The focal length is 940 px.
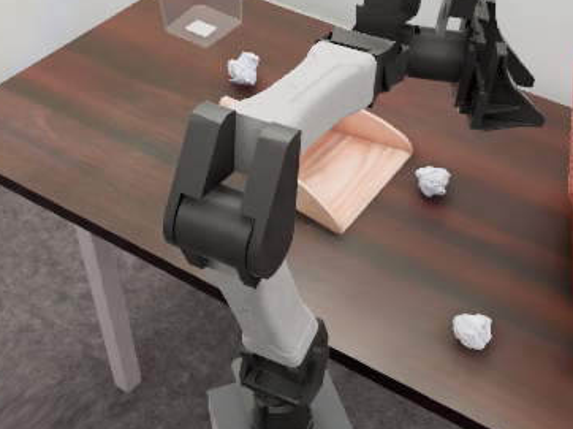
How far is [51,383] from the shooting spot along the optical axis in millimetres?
2015

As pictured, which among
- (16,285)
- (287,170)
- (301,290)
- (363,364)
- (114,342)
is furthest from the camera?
(16,285)

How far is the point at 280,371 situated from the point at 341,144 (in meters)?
0.506

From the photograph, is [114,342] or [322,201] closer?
[322,201]

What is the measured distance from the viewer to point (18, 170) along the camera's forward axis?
1.400 m

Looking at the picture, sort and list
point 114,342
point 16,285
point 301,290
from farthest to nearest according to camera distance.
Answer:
point 16,285 > point 114,342 > point 301,290

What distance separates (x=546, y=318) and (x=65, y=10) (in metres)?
1.914

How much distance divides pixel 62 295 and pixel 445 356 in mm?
1278

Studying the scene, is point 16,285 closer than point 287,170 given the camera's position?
No

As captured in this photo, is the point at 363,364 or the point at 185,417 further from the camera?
the point at 185,417

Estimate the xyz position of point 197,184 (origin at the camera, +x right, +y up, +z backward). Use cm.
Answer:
(-7.1, 2.4, -76.1)

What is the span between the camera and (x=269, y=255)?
0.765 metres

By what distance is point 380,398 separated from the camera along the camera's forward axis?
1.948 metres

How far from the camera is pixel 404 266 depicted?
48.38 inches

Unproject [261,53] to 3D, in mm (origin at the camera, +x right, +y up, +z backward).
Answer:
(-42, 276, -1602)

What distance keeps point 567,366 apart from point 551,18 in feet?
4.960

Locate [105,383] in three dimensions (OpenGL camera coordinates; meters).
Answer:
(-0.373, -0.349, -2.008)

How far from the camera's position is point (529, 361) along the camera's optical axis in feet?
3.640

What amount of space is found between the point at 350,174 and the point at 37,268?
44.81 inches

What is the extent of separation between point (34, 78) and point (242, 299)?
870mm

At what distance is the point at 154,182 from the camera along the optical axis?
1368 mm

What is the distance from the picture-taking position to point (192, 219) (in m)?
0.764

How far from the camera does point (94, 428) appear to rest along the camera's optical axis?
6.338 feet
